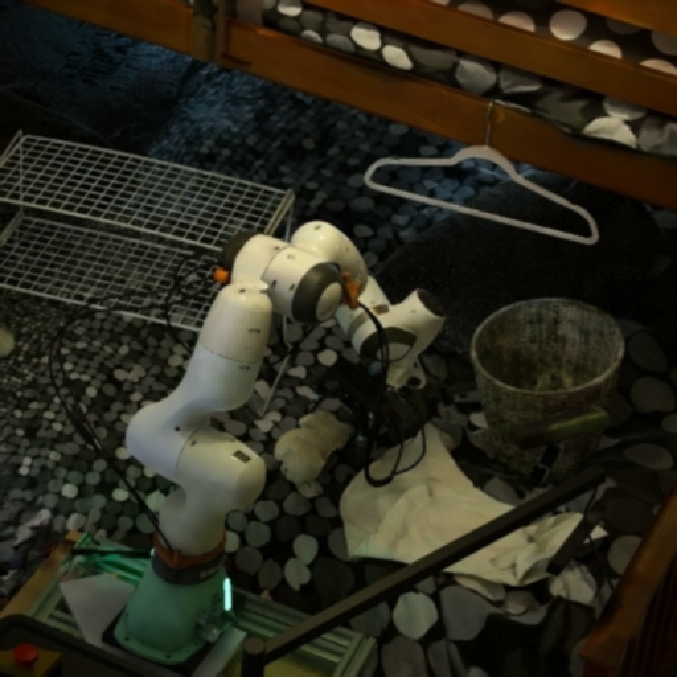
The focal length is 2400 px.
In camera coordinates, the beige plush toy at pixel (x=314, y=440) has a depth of 4.45 metres.
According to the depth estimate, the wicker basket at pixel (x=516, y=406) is 4.35 metres from the camera.
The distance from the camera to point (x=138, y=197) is 5.15 metres.
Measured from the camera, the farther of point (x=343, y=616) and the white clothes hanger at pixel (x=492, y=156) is the white clothes hanger at pixel (x=492, y=156).
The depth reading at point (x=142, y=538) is 4.41 metres.
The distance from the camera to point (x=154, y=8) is 4.40 metres.
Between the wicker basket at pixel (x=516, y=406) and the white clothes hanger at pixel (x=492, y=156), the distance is 0.46 metres.
